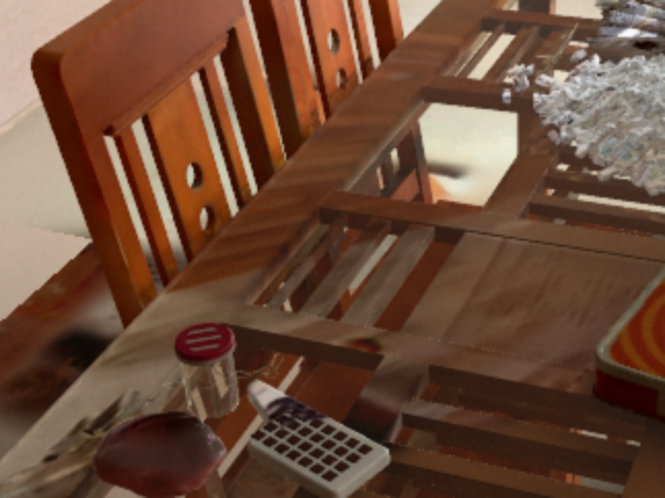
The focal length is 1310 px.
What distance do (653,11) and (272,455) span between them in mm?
1165

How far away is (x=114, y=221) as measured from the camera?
1.512m

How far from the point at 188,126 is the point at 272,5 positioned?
0.264 meters

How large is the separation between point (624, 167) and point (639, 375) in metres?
0.511

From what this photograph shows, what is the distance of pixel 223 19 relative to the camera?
1715mm

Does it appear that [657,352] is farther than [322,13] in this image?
No

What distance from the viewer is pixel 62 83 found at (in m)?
1.433

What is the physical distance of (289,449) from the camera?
1.264m

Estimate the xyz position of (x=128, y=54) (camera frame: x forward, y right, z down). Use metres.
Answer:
(1.535, -0.232, -0.222)

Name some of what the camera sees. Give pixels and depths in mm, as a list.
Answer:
- dark red pouch (165, 461): 1231 mm

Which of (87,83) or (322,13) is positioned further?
(322,13)

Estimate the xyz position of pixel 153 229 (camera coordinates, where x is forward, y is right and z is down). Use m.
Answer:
(1.605, -0.215, -0.023)

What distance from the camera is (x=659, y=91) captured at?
1.853 meters

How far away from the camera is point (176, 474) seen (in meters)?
1.220

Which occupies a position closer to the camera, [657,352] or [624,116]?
[657,352]

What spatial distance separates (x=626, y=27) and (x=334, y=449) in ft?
3.546

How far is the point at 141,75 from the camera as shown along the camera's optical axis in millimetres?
1556

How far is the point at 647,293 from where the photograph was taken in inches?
54.53
